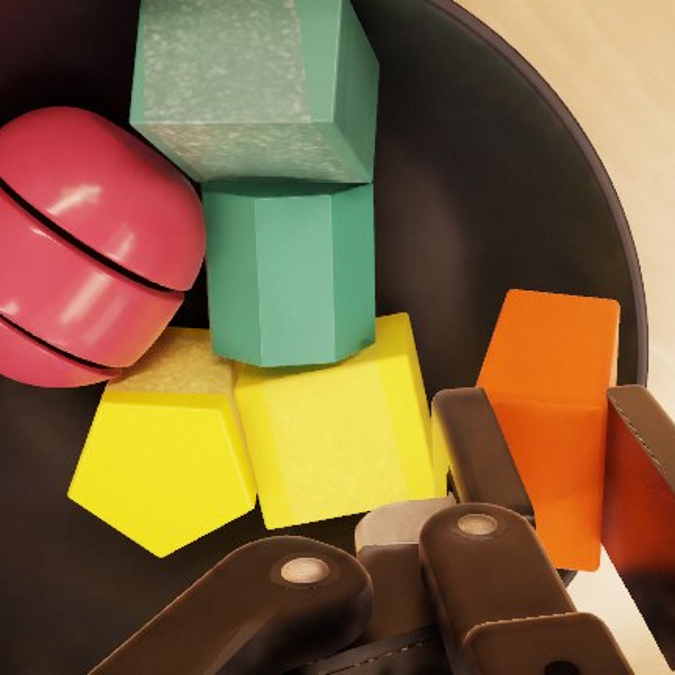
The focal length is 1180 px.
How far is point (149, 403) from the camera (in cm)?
24.8
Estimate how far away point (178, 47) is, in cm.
22.0
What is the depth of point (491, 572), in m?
0.110
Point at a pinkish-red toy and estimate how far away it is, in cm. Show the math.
Pixel: (122, 177)
Edges: (4, 125), (202, 257)
Size in the image = sqrt((202 - 4)**2 + (257 - 125)**2) = 238 px
True size ~ 4.7 cm
Distance = focal length * true size / size in the image = 1180 * 4.7 / 238 = 23.3 cm
